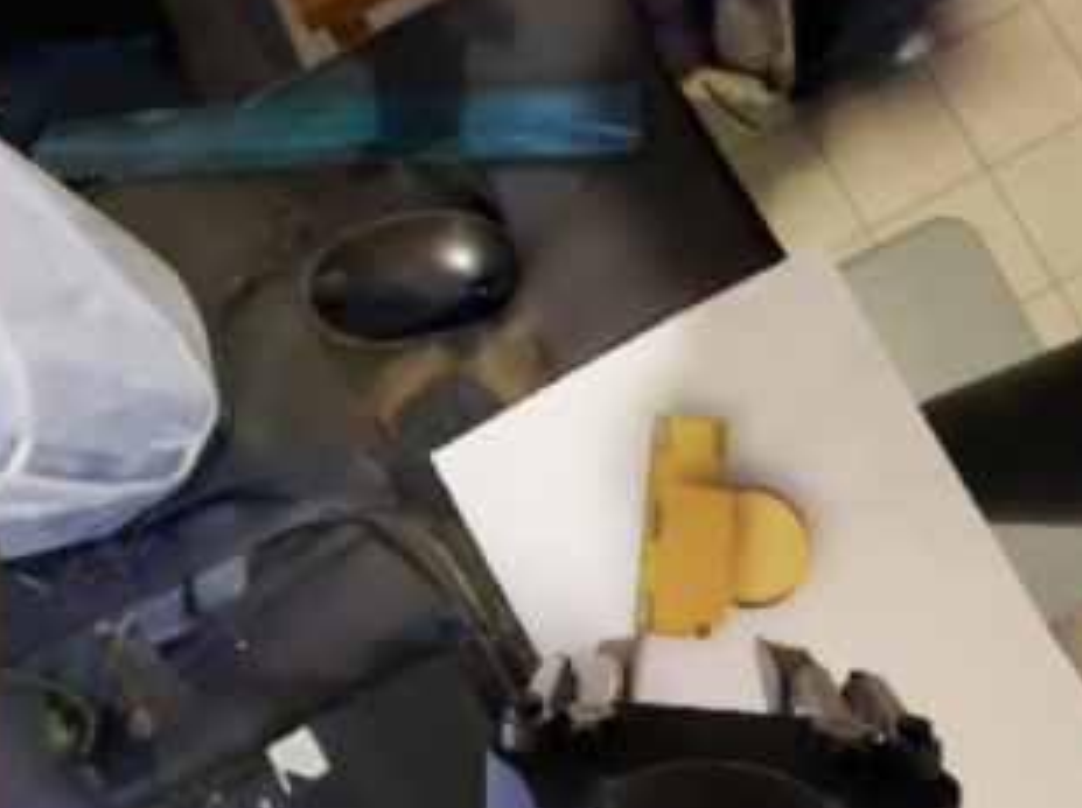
the black computer mouse seen at (460, 260) distance from lens ... 262 mm
true width of the round wooden disc seen at (768, 550) ... 38 mm
the black computer mouse seen at (460, 260) estimated length ... 99 mm
the round wooden disc seen at (768, 550) z distance from camera ... 267 mm
the black computer mouse seen at (460, 260) width, estimated ... 56 mm
